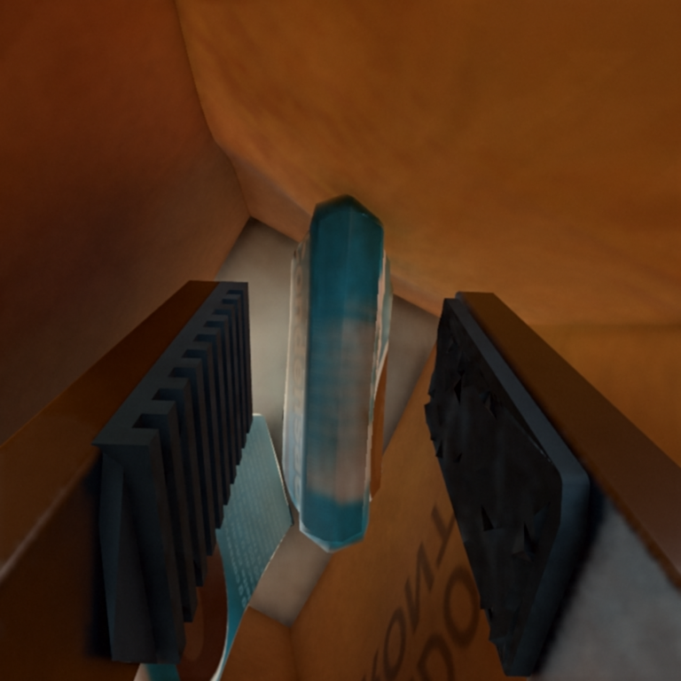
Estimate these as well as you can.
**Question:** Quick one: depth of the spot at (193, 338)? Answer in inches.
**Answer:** About 2.0in.

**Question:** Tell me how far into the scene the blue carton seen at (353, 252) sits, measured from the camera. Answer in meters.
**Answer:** About 0.099m.

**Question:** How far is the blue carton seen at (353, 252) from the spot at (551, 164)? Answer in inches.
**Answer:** About 1.8in.

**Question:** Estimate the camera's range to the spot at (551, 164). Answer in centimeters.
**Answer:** About 5.9cm.

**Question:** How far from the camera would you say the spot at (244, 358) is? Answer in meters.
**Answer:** About 0.070m.

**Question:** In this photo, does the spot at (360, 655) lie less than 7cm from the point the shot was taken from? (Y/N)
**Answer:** N.

